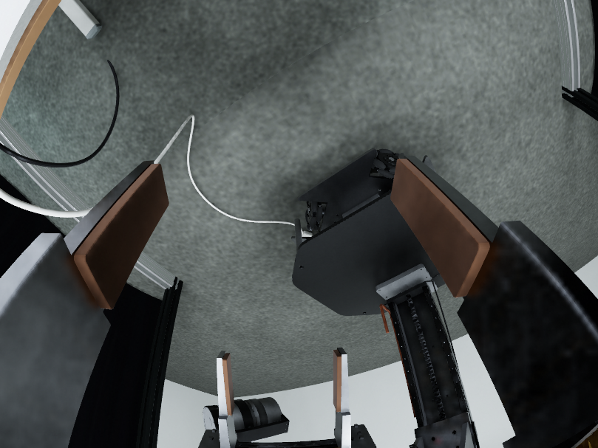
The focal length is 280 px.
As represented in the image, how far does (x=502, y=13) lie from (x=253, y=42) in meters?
0.780

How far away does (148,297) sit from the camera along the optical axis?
137.0cm

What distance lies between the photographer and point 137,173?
0.072 meters

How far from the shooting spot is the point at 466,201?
0.200ft

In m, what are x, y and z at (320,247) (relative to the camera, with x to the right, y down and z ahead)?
(0.054, 0.060, 0.721)

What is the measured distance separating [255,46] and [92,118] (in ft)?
1.902

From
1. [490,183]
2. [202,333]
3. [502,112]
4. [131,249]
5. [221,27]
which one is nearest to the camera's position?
[131,249]

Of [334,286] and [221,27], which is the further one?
[334,286]

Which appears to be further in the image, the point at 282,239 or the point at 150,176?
the point at 282,239

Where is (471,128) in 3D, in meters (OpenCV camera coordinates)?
(0.613, -0.331, 0.842)

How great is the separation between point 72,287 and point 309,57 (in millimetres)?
789

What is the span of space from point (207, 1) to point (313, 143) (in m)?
0.530

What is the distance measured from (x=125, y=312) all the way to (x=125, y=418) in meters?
0.537

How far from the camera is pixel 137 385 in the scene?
0.989 metres

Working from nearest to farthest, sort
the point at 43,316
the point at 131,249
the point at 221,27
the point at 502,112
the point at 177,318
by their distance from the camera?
the point at 43,316 < the point at 131,249 < the point at 221,27 < the point at 502,112 < the point at 177,318

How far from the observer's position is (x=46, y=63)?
544mm

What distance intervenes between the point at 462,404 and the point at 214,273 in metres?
1.124

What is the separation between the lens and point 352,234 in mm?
696

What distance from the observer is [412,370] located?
679mm

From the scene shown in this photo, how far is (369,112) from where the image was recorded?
80.0cm

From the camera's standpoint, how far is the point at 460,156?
92.1cm

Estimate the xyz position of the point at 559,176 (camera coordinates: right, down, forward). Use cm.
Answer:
(133.8, -22.3, 101.1)

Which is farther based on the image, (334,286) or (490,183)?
(490,183)
